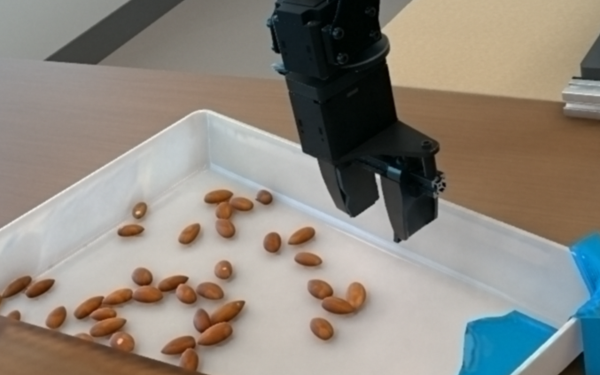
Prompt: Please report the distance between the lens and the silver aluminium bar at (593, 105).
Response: Close to 0.709 m.

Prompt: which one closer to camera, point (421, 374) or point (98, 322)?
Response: Point (421, 374) is closer.

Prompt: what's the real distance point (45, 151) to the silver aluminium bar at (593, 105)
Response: Roughly 0.451 m.

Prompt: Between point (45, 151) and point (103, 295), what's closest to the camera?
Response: It's point (103, 295).

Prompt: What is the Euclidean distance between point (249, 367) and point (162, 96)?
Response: The distance is about 0.388 m.

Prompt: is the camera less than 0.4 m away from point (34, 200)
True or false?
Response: False

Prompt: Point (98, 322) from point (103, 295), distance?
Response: My estimate is 0.038 m.

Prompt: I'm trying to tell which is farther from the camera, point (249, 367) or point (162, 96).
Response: I'd go with point (162, 96).

